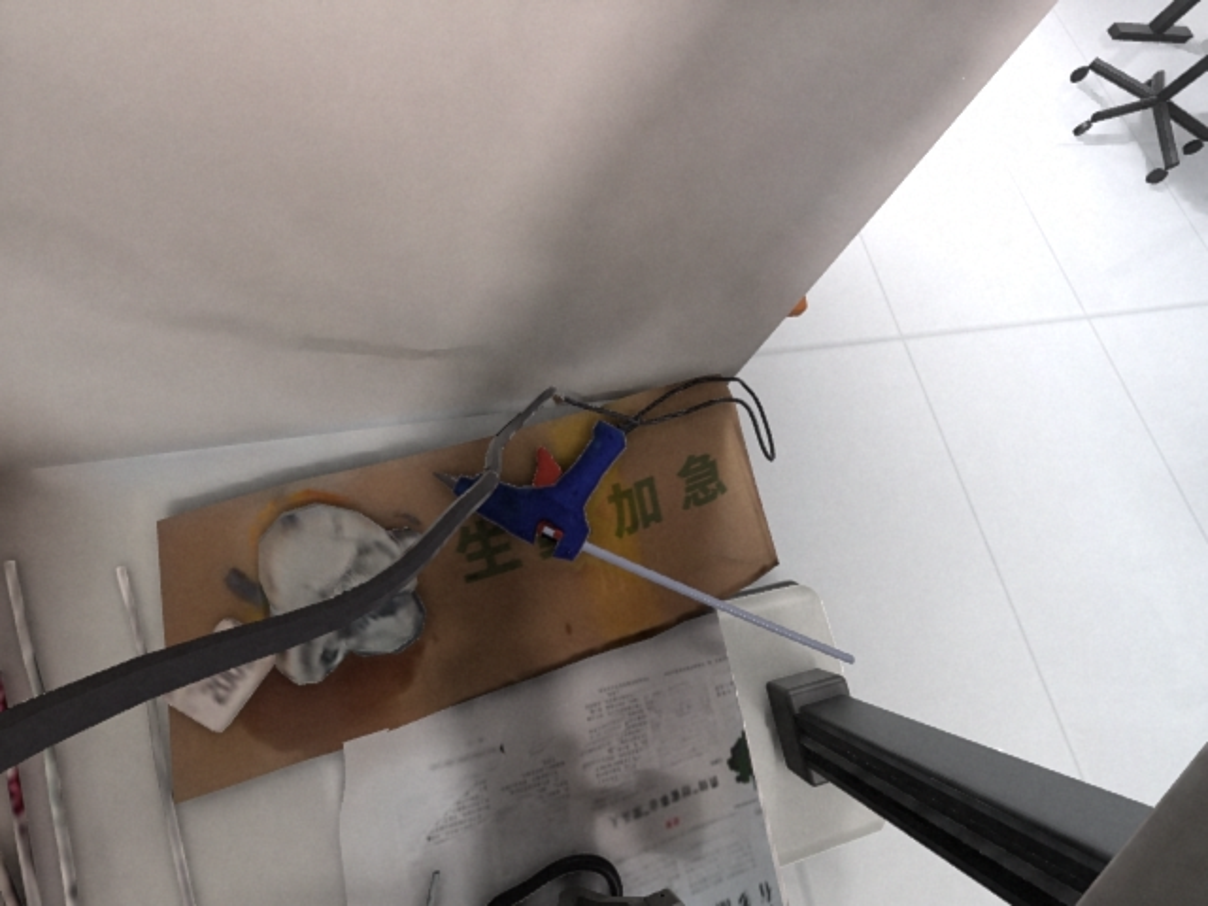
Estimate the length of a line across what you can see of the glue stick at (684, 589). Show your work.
True size ≈ 23.7 cm
Edges: (583, 546), (854, 662)
Size in the image = √((854 − 583)² + (662 − 546)²) = 295 px
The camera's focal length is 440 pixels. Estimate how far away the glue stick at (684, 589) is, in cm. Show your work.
Distance from the camera = focal length × true size ÷ size in the image = 440 × 23.7 ÷ 295 = 35.3 cm
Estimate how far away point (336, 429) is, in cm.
35.6
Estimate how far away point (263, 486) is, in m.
0.343
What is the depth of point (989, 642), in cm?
118.0
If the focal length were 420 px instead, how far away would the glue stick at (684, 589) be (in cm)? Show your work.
Distance from the camera = focal length × true size ÷ size in the image = 420 × 23.7 ÷ 295 = 33.7 cm
